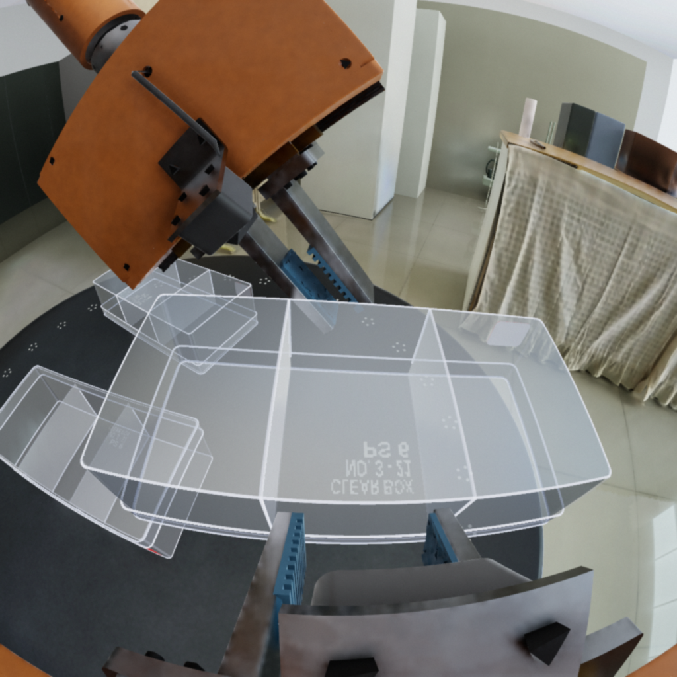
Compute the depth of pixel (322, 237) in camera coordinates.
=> 0.150 metres
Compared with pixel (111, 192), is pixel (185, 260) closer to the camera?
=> No
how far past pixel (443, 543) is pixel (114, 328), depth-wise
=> 0.297 metres
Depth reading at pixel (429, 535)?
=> 0.103 metres
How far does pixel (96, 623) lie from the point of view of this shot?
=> 0.147 metres
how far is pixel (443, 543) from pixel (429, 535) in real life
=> 0.016 metres
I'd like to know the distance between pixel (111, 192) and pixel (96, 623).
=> 0.284 metres
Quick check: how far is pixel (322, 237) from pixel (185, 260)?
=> 0.441 metres
